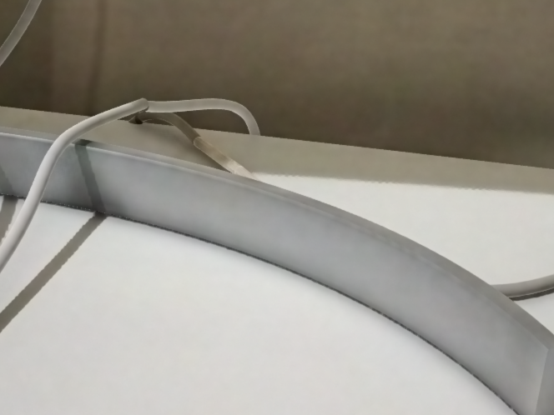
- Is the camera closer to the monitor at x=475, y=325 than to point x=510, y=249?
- Yes
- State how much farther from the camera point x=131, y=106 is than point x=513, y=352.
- 149 mm
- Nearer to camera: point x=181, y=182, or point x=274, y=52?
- Point x=181, y=182
